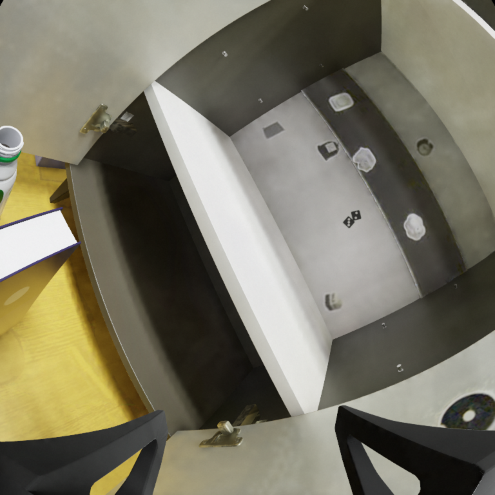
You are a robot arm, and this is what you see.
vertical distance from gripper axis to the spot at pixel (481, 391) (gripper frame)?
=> down by 30 millimetres
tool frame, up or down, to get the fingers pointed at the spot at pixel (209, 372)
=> down
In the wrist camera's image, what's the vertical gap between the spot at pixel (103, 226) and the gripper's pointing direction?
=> up by 111 millimetres
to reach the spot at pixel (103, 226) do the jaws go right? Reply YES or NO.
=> NO
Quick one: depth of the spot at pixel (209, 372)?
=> 432 millimetres
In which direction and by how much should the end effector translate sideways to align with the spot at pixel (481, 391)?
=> right by 171 millimetres
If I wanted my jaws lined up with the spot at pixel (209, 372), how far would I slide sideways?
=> left by 72 millimetres
